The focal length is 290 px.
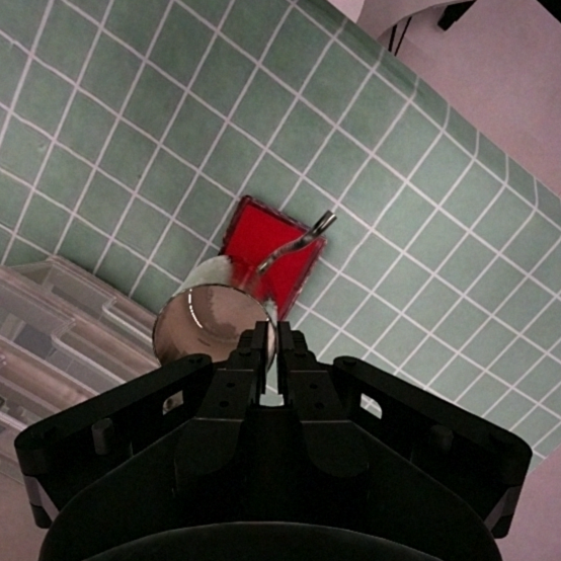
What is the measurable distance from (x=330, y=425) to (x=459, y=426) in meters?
0.038

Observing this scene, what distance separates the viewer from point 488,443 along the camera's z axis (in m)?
0.071

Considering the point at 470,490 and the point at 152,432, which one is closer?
the point at 470,490

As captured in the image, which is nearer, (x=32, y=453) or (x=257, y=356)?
(x=32, y=453)

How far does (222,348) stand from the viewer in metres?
0.218

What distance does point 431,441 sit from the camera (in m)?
0.075

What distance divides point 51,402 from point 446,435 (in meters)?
0.204

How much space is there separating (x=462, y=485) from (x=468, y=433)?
0.012 meters

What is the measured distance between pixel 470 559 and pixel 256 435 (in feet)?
0.149

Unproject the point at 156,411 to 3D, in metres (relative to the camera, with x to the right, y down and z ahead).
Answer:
(-0.039, 0.041, 0.089)

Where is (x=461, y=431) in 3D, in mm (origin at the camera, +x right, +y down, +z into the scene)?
(46, 39, 75)

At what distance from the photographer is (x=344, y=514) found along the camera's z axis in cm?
5.2

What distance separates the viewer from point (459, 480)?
6.9cm

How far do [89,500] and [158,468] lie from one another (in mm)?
13

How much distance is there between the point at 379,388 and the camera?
0.093 m

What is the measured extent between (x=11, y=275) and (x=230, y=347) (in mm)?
170

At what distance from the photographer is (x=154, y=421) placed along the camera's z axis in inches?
3.48

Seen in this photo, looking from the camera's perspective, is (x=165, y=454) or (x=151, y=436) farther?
(x=151, y=436)

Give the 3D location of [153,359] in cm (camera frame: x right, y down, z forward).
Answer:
(-10.4, 6.4, 23.1)

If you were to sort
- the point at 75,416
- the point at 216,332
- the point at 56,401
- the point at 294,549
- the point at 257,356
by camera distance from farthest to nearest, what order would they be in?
the point at 216,332 → the point at 56,401 → the point at 257,356 → the point at 75,416 → the point at 294,549

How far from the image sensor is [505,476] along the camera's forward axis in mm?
68

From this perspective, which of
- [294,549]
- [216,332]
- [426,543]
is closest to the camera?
[294,549]

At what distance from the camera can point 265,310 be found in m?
0.146
